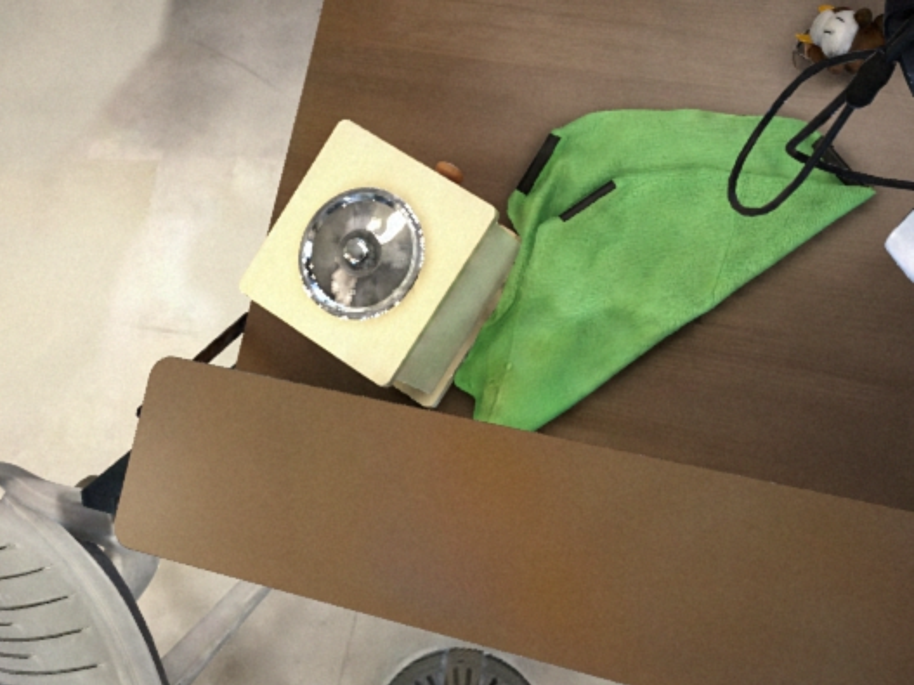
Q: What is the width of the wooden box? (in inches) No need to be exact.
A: 7
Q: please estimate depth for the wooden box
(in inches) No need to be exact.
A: 44
